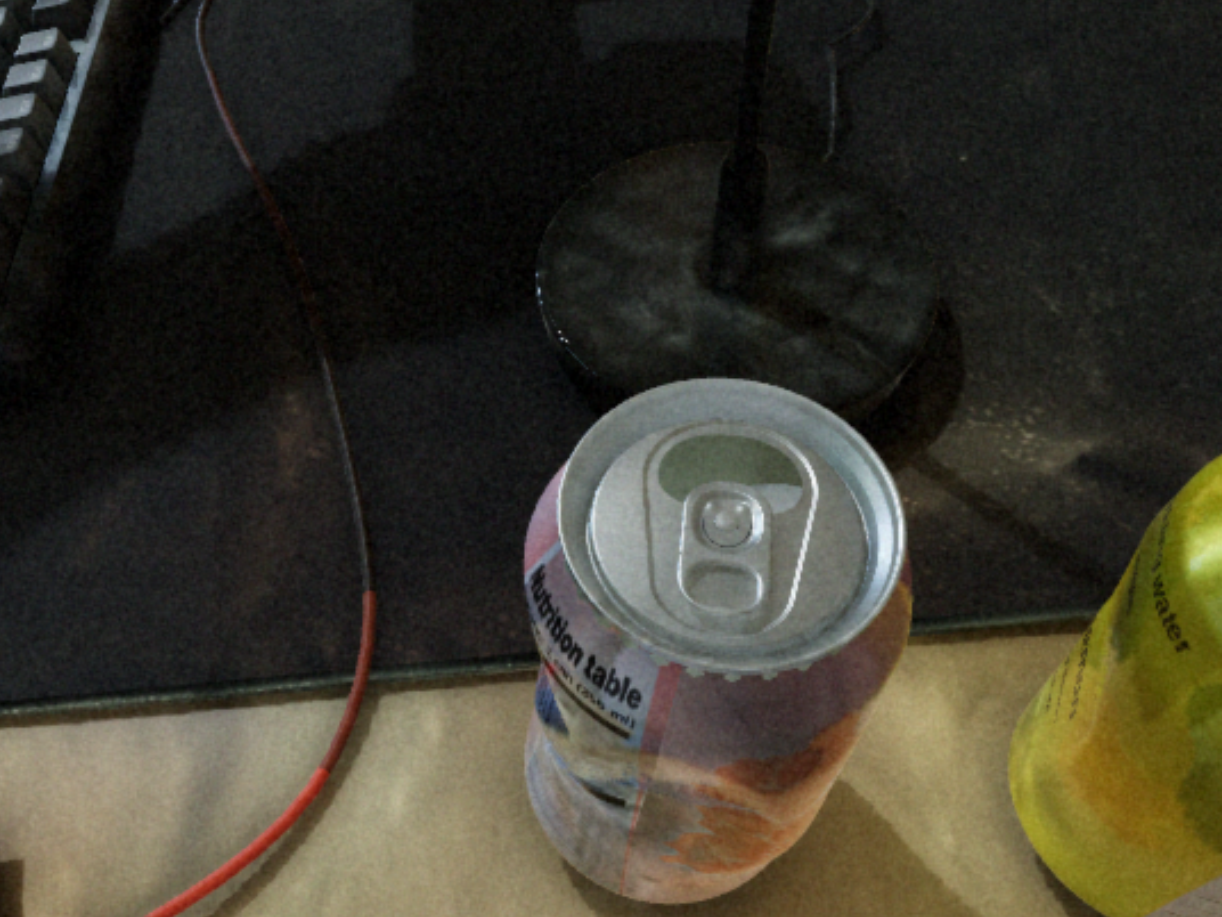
1. In the real world, how wide is the pink can @ (710,728)? No need to be exact.
0.06 m
2. Which is the far one, the black desk lamp @ (805,256) or the pink can @ (710,728)?
the black desk lamp
3. camera to the black desk mat @ (142,448) distance pls
No need to be exact.
0.33 m
